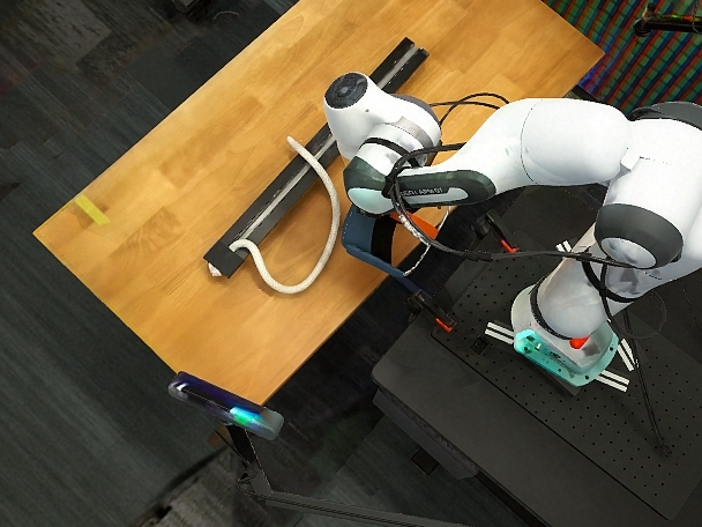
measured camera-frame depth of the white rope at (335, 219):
170 cm
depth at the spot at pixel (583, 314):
123 cm
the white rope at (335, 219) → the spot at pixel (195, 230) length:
30 cm
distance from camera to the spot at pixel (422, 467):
222 cm
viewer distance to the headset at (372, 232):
150 cm
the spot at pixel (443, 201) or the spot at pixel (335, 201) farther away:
the spot at pixel (335, 201)
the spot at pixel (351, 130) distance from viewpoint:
122 cm
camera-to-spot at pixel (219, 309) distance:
166 cm
